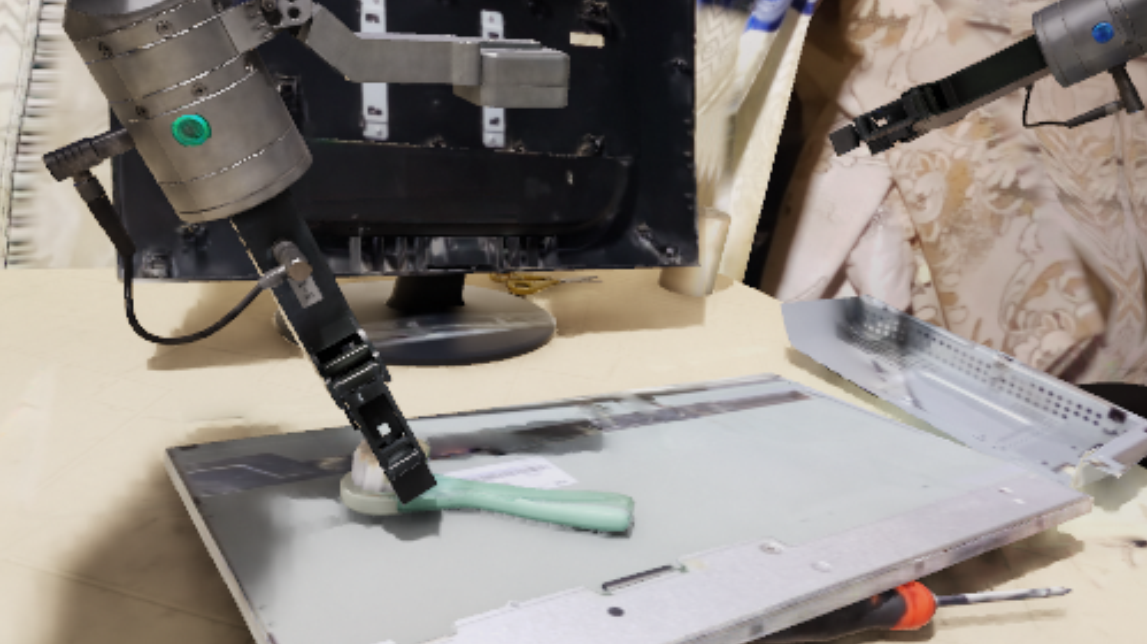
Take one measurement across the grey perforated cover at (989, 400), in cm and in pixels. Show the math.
Actual span ≈ 29.8 cm
Edges: (779, 304), (1130, 466)
Span in pixels = √((1130 - 779)² + (466 - 304)²) = 387 px
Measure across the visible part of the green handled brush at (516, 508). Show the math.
Actual span ≈ 13.6 cm
Edges: (347, 473), (624, 531)
Span in pixels = √((624 - 347)² + (531 - 473)²) = 283 px
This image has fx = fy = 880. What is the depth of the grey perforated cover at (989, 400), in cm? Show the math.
Depth = focal length · actual span / span in pixels = 880 · 29.8 / 387 = 67.8 cm
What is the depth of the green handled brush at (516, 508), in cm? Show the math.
Depth = focal length · actual span / span in pixels = 880 · 13.6 / 283 = 42.3 cm
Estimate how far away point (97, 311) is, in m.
0.654
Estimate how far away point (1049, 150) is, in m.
1.308
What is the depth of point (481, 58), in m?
0.368
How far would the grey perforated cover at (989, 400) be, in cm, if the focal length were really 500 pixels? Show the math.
Depth = focal length · actual span / span in pixels = 500 · 29.8 / 387 = 38.5 cm
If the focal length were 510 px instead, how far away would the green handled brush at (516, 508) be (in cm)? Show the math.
Depth = focal length · actual span / span in pixels = 510 · 13.6 / 283 = 24.5 cm
